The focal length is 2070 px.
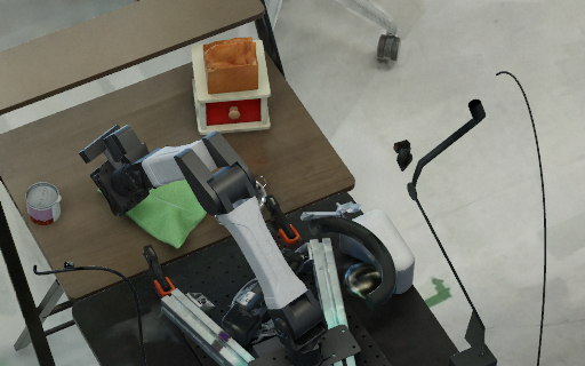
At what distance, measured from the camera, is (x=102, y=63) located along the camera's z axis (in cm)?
416.0

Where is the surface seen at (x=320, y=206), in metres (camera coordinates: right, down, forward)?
(0.054, 0.046, 4.016)

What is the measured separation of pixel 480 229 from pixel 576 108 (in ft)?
1.557

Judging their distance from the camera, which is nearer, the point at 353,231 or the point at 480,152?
the point at 353,231

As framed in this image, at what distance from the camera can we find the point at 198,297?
3.847m

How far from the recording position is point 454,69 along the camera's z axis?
5303 millimetres

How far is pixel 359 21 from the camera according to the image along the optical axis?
540.2 centimetres

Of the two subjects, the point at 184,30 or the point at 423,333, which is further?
the point at 184,30

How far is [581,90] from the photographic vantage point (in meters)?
5.267

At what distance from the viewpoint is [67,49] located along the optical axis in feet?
13.726

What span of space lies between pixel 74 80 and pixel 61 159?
0.164 meters

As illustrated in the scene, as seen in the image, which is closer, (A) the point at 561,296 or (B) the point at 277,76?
(B) the point at 277,76

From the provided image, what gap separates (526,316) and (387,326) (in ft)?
3.437

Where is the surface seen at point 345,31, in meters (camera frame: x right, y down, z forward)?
(0.138, -0.394, 5.377)

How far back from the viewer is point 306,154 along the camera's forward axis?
4.182m

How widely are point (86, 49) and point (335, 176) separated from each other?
22.30 inches

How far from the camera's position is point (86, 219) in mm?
4071
